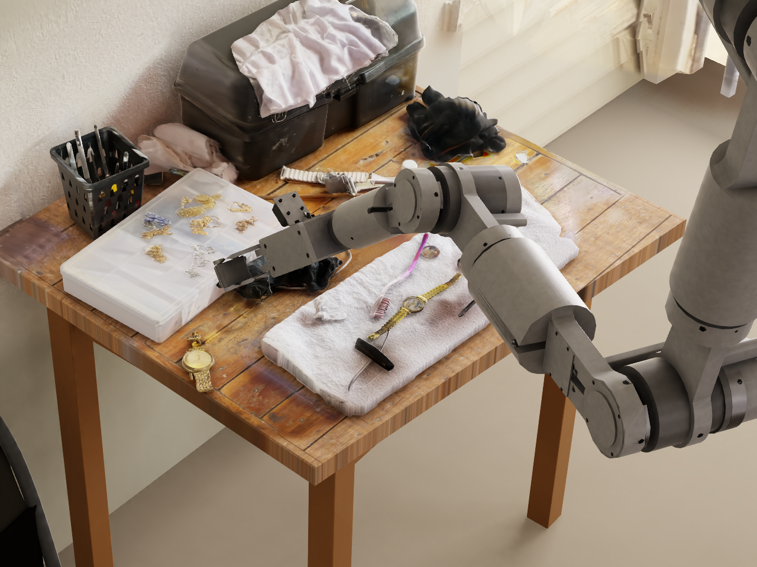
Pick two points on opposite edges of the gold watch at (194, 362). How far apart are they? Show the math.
Real span ≈ 4.2 cm
Opposite edges: (182, 362), (214, 362)
Apparent span = 214 - 182 = 32 px
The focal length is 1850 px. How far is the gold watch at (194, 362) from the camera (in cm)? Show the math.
Depth = focal length * real span / apparent span = 1850 * 4.2 / 32 = 242.8 cm
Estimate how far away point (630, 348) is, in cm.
351.8
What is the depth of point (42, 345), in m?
2.80
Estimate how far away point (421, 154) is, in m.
2.79
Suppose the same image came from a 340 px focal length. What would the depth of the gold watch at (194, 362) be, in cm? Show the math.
Depth = focal length * real span / apparent span = 340 * 4.2 / 32 = 44.6 cm
